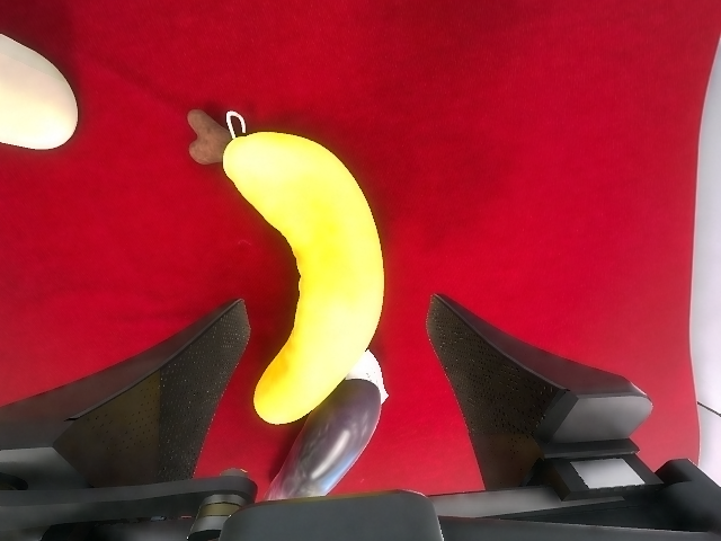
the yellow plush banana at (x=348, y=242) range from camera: 10.8 centimeters
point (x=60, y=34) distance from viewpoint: 11.9 centimeters
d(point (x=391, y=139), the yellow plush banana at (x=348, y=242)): 8.1 centimeters
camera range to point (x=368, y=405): 14.6 centimeters
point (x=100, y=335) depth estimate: 16.1 centimeters
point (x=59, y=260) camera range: 14.7 centimeters
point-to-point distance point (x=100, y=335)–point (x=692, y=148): 43.0 centimeters
